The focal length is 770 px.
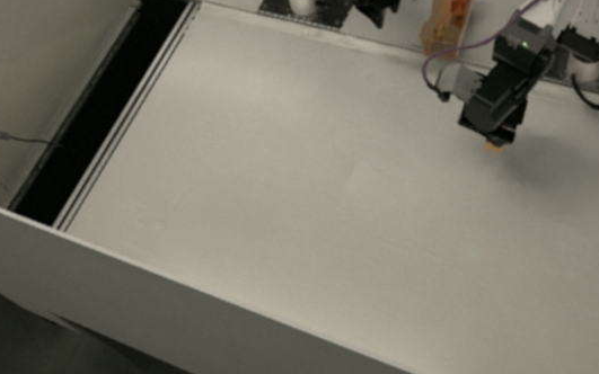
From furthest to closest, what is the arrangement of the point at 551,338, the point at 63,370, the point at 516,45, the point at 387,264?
1. the point at 63,370
2. the point at 387,264
3. the point at 551,338
4. the point at 516,45

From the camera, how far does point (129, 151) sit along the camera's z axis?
1.642 meters

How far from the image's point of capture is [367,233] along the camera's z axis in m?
1.458

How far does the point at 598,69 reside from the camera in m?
1.473

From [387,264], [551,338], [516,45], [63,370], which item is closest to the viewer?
[516,45]

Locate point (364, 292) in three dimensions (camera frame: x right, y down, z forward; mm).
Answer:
(118, 191, 1407)

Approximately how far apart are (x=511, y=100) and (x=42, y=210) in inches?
45.83

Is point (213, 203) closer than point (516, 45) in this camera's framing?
No

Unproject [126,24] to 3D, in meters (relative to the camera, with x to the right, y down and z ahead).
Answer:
(-0.425, -0.401, 1.883)

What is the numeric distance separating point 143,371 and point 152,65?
92.7cm

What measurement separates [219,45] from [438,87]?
1.982 feet

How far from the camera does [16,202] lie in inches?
67.70

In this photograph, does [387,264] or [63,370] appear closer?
[387,264]

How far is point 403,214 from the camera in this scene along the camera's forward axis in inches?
57.57

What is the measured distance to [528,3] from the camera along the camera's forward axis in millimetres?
1145

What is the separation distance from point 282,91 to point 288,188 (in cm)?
23.4

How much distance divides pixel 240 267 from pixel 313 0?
0.613m

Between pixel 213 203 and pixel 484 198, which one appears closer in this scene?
pixel 484 198

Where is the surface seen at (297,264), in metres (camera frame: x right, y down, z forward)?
(-0.004, 0.145, 1.456)

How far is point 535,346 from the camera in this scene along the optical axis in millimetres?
1311

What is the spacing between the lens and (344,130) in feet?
5.150

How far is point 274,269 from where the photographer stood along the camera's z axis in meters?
1.459

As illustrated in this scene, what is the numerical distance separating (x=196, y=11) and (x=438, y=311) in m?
0.909
